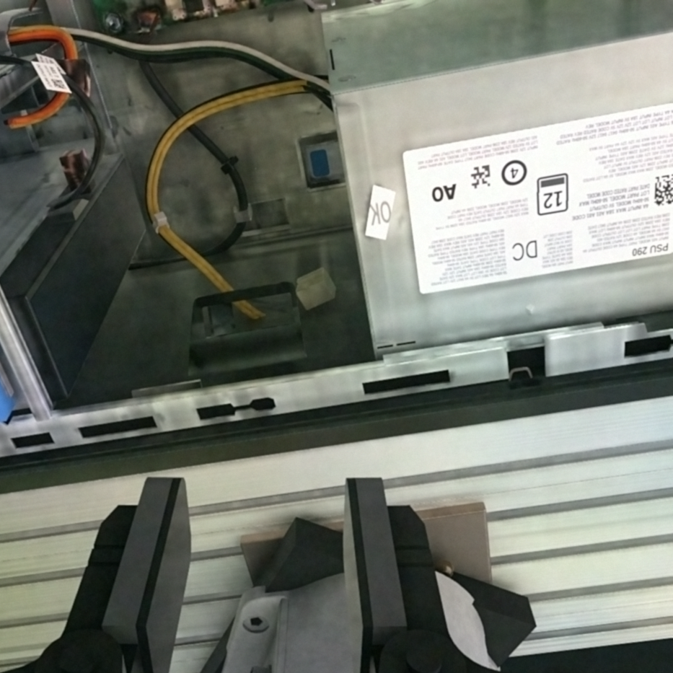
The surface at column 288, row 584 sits 34.5 centimetres from the gripper's fingertips.
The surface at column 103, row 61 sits 26.9 centimetres from the gripper's fingertips.
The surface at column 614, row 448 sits 38.7 centimetres from the gripper's fingertips.
